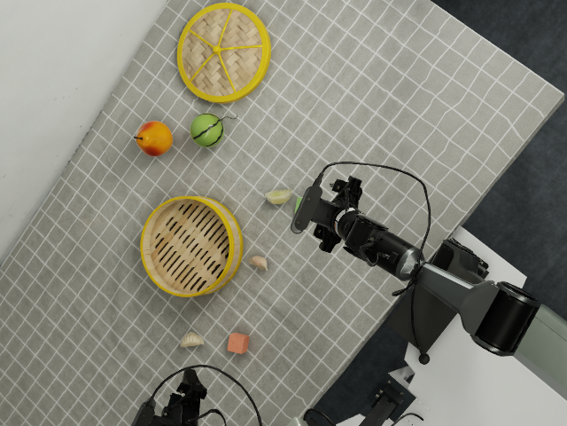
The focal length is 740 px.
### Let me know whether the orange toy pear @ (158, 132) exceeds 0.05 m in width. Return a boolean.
true

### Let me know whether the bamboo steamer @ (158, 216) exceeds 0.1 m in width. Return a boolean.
true

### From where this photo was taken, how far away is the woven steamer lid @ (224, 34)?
roughly 1.59 m

